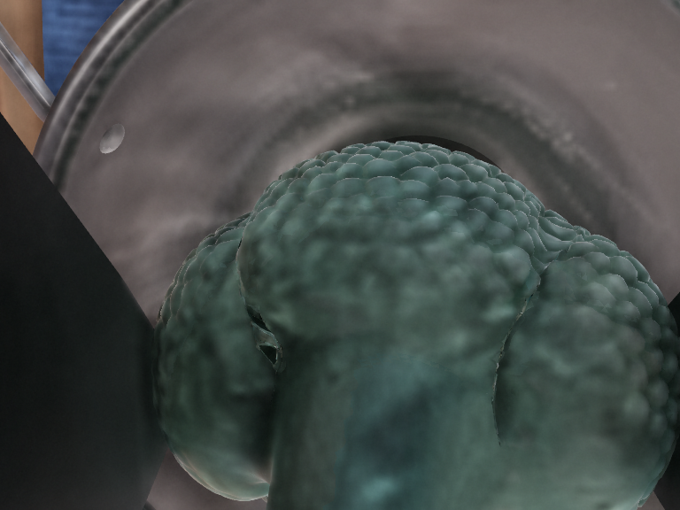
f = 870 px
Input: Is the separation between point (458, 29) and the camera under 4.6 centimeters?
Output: Nope.
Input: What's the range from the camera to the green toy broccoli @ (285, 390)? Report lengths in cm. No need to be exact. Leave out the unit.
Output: 8
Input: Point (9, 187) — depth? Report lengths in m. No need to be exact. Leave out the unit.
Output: 0.06
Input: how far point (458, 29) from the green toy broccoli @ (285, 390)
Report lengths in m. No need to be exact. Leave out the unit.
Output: 0.06
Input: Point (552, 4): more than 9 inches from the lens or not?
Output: Nope.
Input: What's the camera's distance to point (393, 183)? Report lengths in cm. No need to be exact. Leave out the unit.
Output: 8
